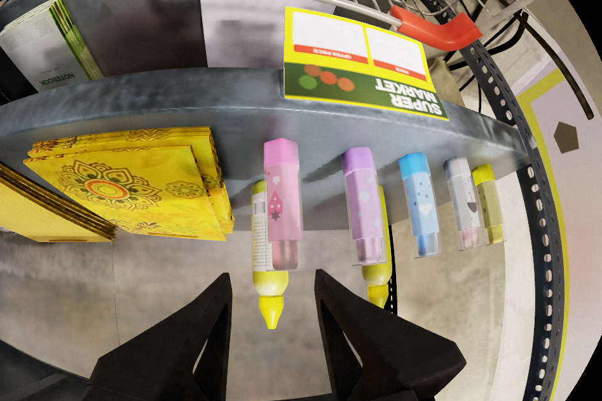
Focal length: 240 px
TCP lateral offset to the point at (70,208): 27.2 cm to the left.
TCP lateral offset to the point at (442,40): 16.3 cm to the right.
TCP lateral offset to the point at (296,161): 1.6 cm to the right.
the point at (296,161) along-axis offset from the gripper tips: 4.9 cm.
